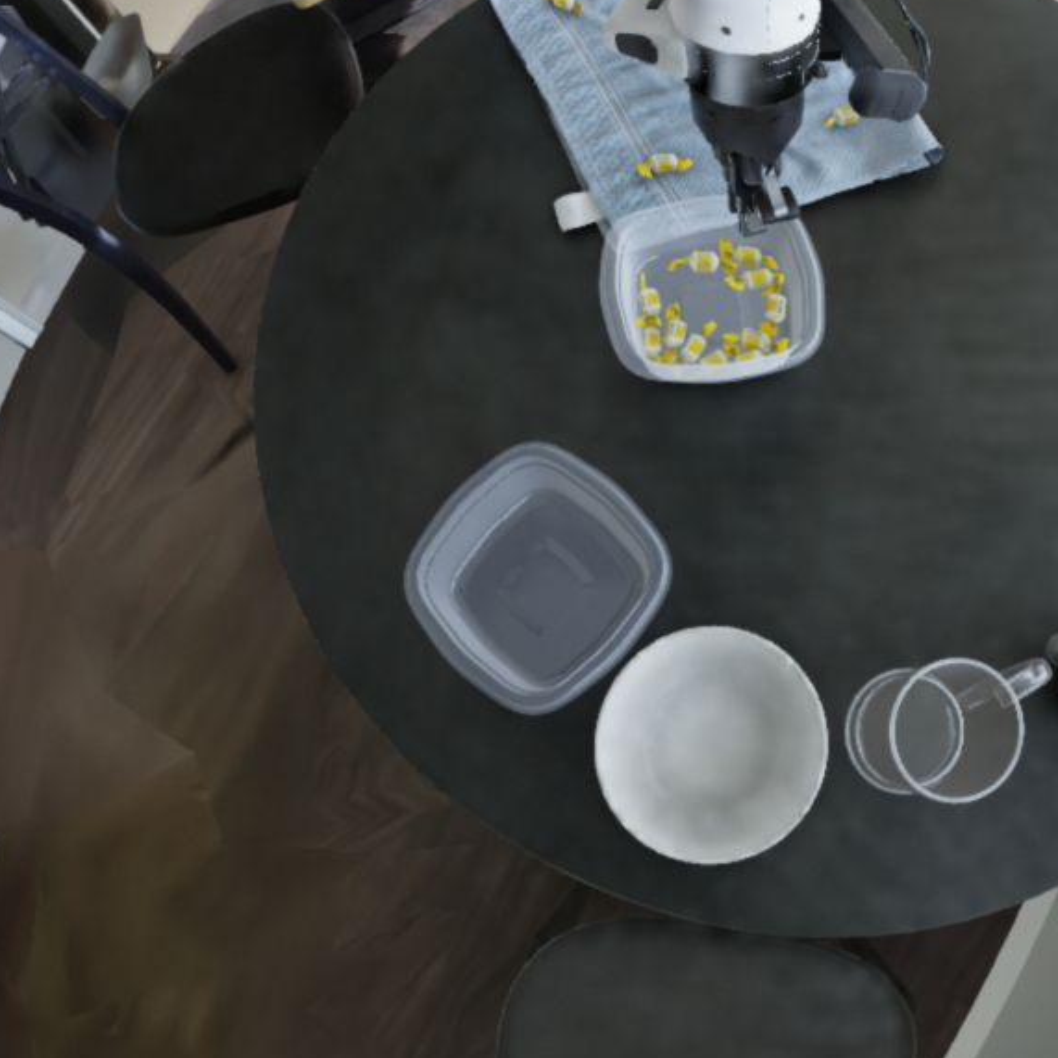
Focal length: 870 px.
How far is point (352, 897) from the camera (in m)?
1.422
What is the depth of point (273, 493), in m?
0.761
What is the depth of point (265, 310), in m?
0.805
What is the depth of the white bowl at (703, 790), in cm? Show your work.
Real size ≈ 16.3 cm
Edge pixels: (711, 626), (711, 863)
Size in the image = 863 − 626 = 237 px
Depth = focal length × real size / size in the image = 870 × 16.3 / 237 = 59.8 cm
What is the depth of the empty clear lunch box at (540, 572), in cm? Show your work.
Real size ≈ 18.0 cm
Edge pixels: (450, 663), (622, 491)
Size in the image = √((622 − 450)² + (663 − 491)²) = 243 px
Depth = focal length × real size / size in the image = 870 × 18.0 / 243 = 64.4 cm
